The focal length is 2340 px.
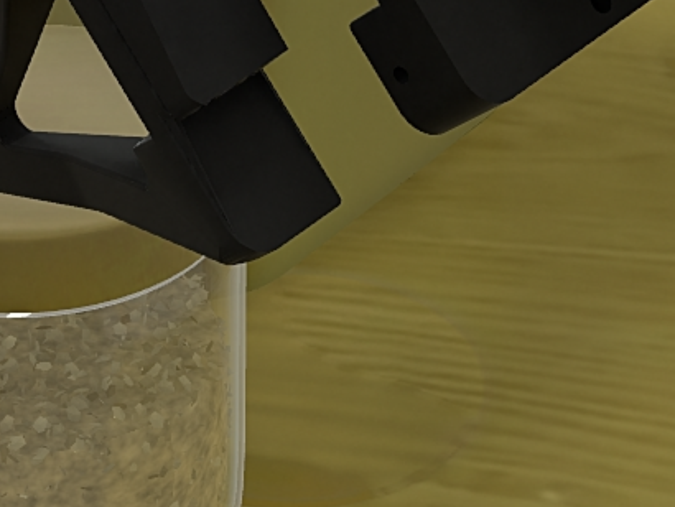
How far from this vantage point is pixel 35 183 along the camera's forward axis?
360 mm

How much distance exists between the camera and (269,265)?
0.596 meters

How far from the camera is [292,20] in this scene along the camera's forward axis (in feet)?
1.817

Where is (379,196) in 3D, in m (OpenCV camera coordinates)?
(0.011, -0.015, 0.633)

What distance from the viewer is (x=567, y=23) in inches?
12.52

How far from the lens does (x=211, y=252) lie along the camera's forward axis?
0.316m

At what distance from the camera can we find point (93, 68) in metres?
0.467

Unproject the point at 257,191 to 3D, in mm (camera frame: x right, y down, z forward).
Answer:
(-11, -8, 314)

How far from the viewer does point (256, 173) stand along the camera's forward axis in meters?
0.315

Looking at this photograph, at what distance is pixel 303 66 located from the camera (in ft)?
1.862

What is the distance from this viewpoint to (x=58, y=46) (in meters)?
0.474

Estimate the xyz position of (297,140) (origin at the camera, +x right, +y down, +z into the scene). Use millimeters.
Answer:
(-6, -15, 321)
